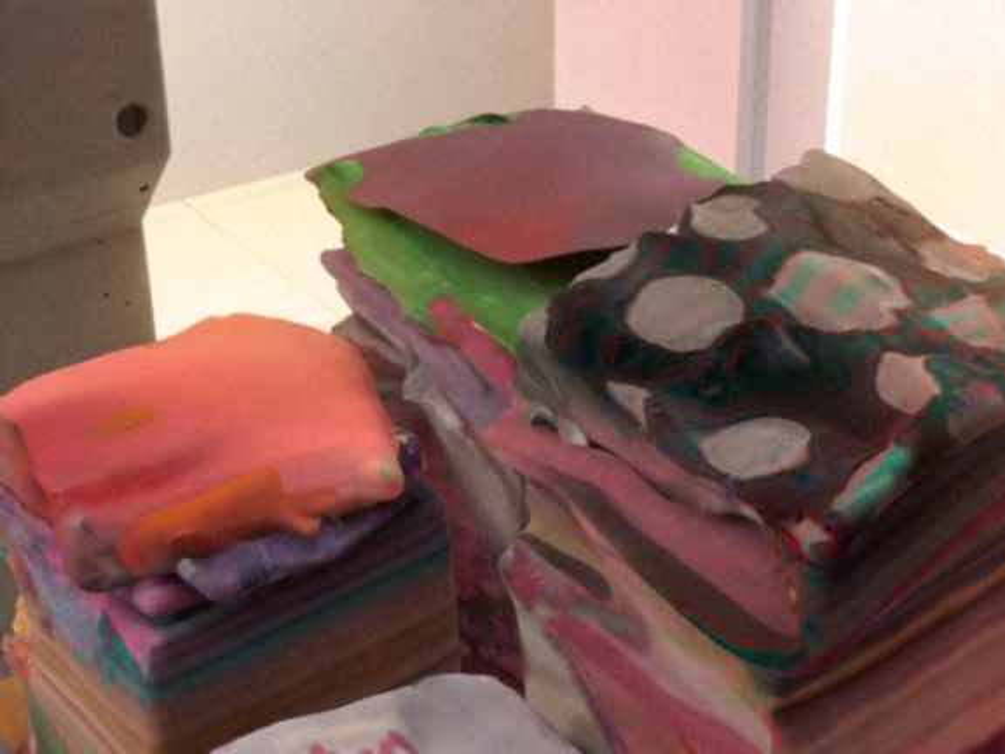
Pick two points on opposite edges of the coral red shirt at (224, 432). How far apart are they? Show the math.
True size ≈ 17.5 cm
Endpoints: (42, 493), (374, 383)
Size in pixels = √((374 − 42)² + (493 − 383)²) = 350 px
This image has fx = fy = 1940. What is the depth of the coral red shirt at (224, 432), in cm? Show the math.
Distance = focal length × true size ÷ size in pixels = 1940 × 17.5 ÷ 350 = 97.0 cm
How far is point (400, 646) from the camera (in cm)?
96.7
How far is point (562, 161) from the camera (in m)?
1.02
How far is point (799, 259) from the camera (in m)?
0.90
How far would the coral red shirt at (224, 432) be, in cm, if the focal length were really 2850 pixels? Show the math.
Distance = focal length × true size ÷ size in pixels = 2850 × 17.5 ÷ 350 = 142.5 cm
